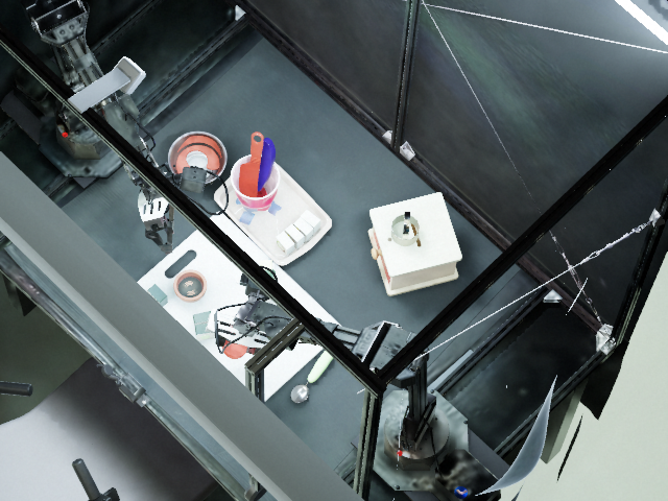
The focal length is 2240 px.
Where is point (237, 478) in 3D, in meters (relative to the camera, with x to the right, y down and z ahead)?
(-0.188, 0.445, 4.367)

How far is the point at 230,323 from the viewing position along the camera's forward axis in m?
4.283

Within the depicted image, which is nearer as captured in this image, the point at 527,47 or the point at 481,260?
the point at 527,47

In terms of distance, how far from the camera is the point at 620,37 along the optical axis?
3593mm

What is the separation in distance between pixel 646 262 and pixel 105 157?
3.907ft

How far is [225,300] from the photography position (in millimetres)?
4502

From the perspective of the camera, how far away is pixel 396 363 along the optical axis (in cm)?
310.4

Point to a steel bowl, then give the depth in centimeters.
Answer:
[191, 157], 462.7 centimeters

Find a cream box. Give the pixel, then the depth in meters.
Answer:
(397, 278), 4.460 meters

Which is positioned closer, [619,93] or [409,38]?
[619,93]

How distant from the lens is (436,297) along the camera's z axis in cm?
452.2

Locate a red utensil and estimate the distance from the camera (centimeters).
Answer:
(245, 177), 452.4 centimeters

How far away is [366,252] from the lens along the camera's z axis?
179.38 inches

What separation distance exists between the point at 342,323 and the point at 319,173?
332 millimetres

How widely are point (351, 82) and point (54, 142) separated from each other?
623 mm

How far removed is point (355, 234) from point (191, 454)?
0.567 metres

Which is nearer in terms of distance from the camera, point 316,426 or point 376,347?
point 376,347

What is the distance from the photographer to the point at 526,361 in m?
4.475

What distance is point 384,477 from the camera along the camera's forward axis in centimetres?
434.8

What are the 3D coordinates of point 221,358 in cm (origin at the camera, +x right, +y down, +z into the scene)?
(-22.3, 21.5, 445.5)
